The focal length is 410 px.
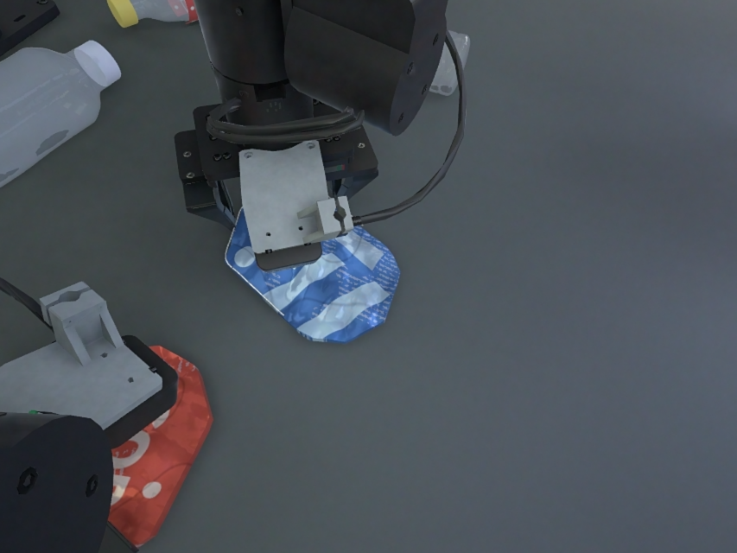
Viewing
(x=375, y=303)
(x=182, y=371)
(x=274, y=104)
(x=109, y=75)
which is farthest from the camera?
(x=109, y=75)

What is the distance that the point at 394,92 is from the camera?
0.581ft

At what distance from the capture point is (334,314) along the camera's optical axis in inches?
12.61

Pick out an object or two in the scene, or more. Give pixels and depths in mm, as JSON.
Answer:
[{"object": "small translucent bottle", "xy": [3, 144], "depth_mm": 340}]

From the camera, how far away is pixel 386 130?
0.20m

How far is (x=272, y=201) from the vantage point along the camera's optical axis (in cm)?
25.1

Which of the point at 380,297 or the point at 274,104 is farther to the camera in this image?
the point at 380,297

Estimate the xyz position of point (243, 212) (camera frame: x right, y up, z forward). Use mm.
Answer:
(-112, 57, 363)

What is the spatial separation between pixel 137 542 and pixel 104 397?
0.11m

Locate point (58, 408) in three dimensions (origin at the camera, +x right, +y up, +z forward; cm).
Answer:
(-13.4, -5.6, 17.6)

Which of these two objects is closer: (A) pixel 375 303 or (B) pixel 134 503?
(B) pixel 134 503

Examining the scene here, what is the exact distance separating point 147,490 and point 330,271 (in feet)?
0.62

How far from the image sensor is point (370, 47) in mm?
174

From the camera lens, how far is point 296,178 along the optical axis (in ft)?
0.84

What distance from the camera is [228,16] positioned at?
0.630 feet

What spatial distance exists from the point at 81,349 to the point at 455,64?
0.938ft

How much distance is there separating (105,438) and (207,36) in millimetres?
193

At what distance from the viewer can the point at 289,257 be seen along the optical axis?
258mm
